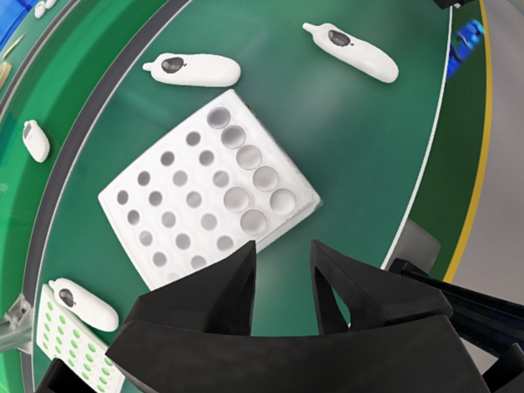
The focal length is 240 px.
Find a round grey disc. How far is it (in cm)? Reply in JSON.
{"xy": [256, 225], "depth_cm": 17.5}
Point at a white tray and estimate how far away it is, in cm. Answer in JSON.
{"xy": [179, 187], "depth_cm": 17.9}
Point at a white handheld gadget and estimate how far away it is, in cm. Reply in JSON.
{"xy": [201, 65], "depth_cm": 20.4}
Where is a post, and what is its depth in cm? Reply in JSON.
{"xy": [28, 304], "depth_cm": 18.6}
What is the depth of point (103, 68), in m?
0.244
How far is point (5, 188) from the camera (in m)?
0.224
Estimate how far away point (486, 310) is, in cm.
29.0
